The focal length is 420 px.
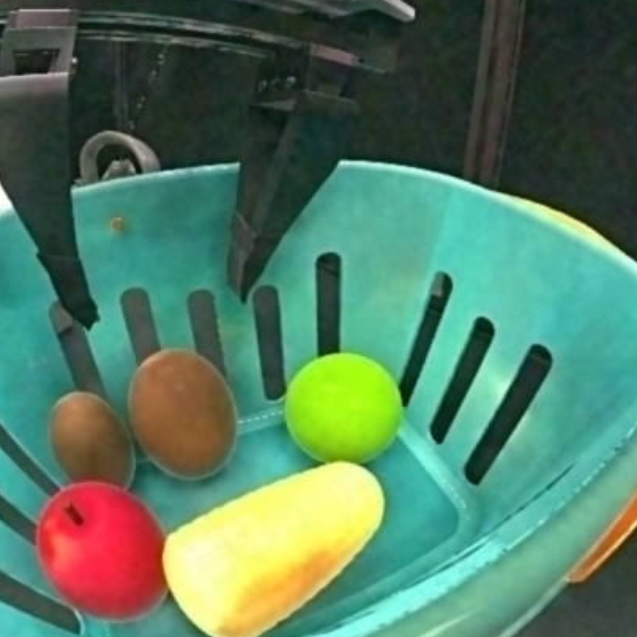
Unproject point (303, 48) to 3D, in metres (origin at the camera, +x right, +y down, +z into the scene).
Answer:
(-0.007, -0.086, 0.114)

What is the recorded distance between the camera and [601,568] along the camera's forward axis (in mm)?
134

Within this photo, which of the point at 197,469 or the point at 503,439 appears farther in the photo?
the point at 503,439

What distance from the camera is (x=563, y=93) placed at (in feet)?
0.65

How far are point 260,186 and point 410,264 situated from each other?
0.288ft

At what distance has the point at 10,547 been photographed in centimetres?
10.1

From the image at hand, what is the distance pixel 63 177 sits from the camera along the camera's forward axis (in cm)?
8.8

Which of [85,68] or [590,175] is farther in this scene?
[85,68]

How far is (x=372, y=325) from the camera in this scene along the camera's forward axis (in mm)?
221

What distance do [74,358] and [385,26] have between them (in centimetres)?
27.2

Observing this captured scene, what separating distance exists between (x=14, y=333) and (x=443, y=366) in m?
0.20

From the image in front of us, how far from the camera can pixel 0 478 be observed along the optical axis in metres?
0.12

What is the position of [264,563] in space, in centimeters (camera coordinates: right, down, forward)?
(-1.8, 7.1, 10.7)

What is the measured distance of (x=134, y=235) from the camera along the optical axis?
16.9cm

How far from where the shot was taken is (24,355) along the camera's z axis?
0.15 meters

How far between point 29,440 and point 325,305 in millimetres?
231

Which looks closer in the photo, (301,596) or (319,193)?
(301,596)

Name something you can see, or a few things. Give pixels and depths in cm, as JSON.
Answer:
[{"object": "white kettle", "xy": [92, 174], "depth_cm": 38.9}, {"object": "toy corn cob", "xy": [303, 538], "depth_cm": 11.6}, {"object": "toy apple", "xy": [108, 574], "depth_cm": 10.0}, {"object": "green ball", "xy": [353, 415], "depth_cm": 16.9}]
